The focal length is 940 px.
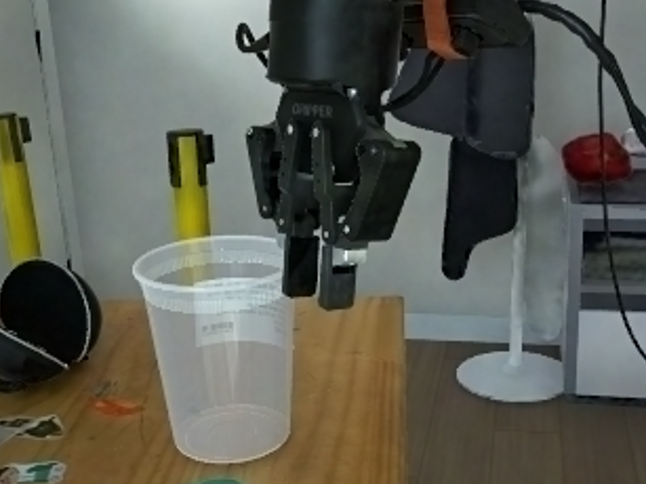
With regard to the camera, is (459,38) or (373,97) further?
(459,38)

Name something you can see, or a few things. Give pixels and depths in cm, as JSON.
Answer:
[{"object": "black oval case", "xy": [43, 306], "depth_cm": 91.3}, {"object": "yellow cylinder", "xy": [19, 222], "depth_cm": 203.2}, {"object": "plastic cup", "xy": [228, 384], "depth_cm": 63.3}]

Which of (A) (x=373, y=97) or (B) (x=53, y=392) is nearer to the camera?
(A) (x=373, y=97)

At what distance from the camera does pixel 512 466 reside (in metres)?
2.413

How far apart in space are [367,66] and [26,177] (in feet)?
5.437

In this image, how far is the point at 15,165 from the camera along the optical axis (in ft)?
6.580

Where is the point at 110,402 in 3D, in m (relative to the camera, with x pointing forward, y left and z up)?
(0.760, 0.172, -0.131)

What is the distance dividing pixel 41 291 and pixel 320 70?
51.3cm

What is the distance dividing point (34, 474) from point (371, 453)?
0.779 ft

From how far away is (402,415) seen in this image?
2.353 ft

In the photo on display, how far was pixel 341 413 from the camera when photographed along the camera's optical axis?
0.725 m

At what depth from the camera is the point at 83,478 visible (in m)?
0.650

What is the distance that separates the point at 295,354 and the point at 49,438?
0.749ft

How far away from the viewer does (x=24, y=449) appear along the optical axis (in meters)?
0.694

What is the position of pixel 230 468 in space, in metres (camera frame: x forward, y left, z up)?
(0.654, 0.065, -0.158)

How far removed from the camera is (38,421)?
73.4 cm

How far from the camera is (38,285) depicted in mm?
916

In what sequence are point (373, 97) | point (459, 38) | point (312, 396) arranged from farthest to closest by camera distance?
point (312, 396) > point (459, 38) > point (373, 97)
